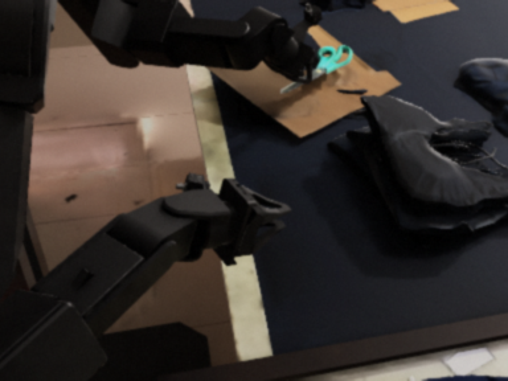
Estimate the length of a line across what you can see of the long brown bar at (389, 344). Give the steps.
Real size ≈ 3.8 cm
Endpoints: (387, 334), (392, 360)
Apparent size = sqrt((392 - 387)^2 + (360 - 334)^2) = 26 px
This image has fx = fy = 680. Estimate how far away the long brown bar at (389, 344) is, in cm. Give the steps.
Depth = focal length * real size / apparent size = 680 * 3.8 / 26 = 99.4 cm
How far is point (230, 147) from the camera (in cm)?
128.8
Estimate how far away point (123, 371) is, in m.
1.599
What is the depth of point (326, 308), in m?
0.993
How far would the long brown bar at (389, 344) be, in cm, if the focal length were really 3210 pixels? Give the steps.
Depth = focal length * real size / apparent size = 3210 * 3.8 / 26 = 469.2 cm
